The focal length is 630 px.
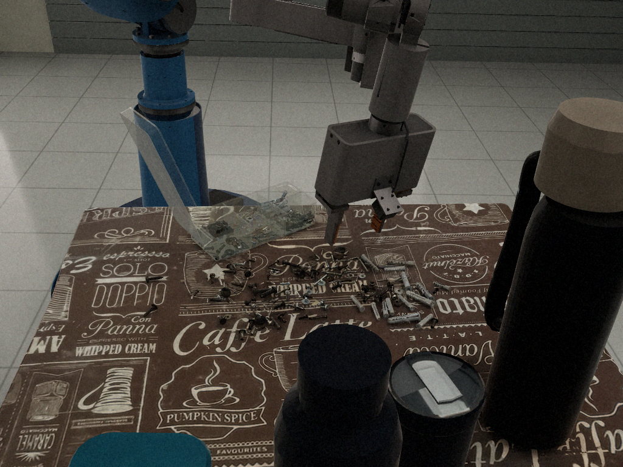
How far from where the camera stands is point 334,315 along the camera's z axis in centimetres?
79.7

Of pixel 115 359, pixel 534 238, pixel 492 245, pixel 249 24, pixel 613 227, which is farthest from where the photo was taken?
pixel 249 24

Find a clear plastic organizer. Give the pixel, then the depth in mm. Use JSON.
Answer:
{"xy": [227, 236], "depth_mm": 871}

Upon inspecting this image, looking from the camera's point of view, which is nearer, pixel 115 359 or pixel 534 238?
pixel 534 238

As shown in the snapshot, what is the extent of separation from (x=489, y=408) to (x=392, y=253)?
0.324m

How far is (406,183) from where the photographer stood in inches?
30.86

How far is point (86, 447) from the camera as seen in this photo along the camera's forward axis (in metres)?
0.462

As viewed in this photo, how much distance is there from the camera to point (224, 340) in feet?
2.469

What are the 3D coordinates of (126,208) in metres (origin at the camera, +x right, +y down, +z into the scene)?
(-0.293, -0.040, 1.000)

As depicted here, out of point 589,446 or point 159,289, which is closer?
point 589,446

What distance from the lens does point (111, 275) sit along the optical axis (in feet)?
2.796

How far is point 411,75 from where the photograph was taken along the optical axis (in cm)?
67.0

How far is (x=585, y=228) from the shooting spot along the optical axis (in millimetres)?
492

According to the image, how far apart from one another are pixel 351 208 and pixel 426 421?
1.745 feet

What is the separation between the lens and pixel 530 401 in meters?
0.588

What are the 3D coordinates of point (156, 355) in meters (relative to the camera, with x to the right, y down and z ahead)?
(-0.178, 0.140, 0.727)

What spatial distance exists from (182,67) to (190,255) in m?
0.706

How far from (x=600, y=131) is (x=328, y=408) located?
285 millimetres
